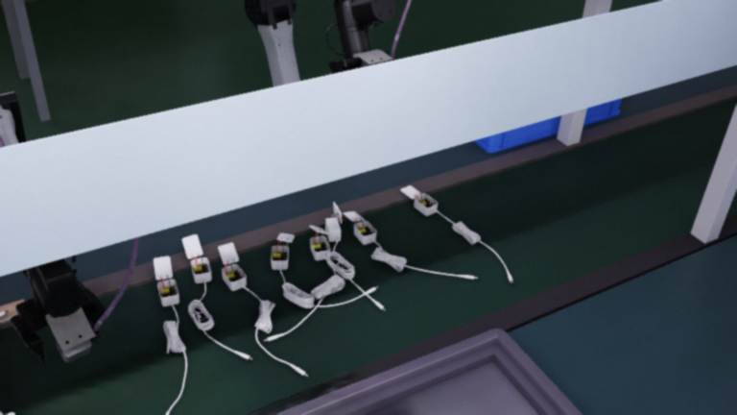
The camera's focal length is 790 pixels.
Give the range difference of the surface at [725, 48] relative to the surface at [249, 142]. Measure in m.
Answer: It's 0.41 m deeper.
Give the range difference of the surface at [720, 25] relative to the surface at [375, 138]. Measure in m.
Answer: It's 0.26 m deeper.
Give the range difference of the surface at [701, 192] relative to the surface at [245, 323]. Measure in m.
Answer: It's 0.41 m deeper.
